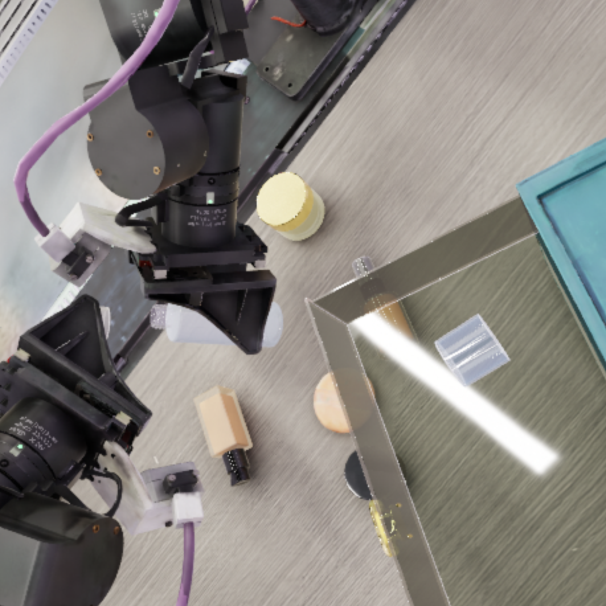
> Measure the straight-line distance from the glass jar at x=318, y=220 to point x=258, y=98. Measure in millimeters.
Approximately 180 mm.
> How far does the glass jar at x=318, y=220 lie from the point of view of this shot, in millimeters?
663 mm from the camera.
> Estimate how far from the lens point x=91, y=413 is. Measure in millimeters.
About 419 mm from the camera.
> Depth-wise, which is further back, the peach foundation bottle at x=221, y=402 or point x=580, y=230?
That's the peach foundation bottle at x=221, y=402.
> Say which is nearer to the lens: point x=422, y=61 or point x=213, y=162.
Point x=213, y=162 is the nearer one.
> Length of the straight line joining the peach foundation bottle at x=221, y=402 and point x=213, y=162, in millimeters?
Close to 255 mm.
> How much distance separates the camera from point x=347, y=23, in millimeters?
Somewhere near 701 mm.
